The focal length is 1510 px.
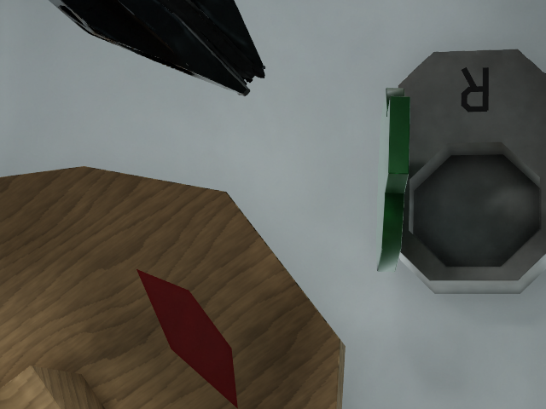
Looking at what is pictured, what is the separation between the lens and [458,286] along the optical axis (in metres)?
0.420

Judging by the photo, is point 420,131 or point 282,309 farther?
point 420,131

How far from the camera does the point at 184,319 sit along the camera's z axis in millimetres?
401

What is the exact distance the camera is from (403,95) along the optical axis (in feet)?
1.291

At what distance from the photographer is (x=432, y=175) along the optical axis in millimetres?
436

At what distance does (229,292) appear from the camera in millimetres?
400

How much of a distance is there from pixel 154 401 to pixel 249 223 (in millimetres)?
54

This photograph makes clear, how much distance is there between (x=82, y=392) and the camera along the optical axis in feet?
1.287

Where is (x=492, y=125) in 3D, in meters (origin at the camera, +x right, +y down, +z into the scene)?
(0.062, -0.022, 0.425)

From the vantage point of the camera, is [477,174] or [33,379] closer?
[33,379]

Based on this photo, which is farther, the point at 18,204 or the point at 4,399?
the point at 18,204

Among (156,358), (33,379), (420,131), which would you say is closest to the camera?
(33,379)

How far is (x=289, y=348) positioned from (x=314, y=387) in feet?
0.040

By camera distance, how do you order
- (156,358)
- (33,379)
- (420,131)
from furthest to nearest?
1. (420,131)
2. (156,358)
3. (33,379)

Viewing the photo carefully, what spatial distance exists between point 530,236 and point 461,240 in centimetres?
1.9

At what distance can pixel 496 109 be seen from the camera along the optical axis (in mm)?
426

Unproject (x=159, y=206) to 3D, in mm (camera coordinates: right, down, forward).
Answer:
(-31, 1, 411)

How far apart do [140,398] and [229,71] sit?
0.295 ft

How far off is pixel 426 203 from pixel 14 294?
11.9 centimetres

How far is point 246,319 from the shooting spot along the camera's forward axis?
397 millimetres

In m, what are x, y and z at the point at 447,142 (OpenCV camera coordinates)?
(0.049, -0.017, 0.426)

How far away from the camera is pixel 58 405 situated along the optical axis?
37.2 centimetres
